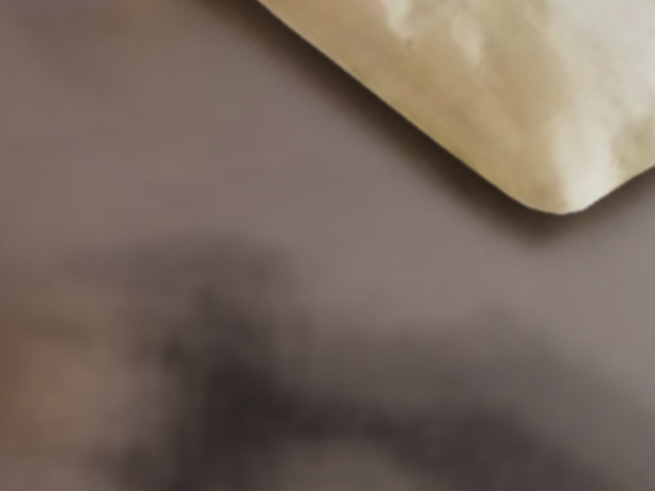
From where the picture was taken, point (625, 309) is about 16.8 cm away.
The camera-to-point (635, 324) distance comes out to 16.7 cm.
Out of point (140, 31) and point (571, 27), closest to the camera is point (571, 27).
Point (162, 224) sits 17.9 cm from the camera.
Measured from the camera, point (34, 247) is 18.0 cm away.
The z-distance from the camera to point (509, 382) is 16.7 cm.
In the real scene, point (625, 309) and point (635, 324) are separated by 0.3 cm, point to point.
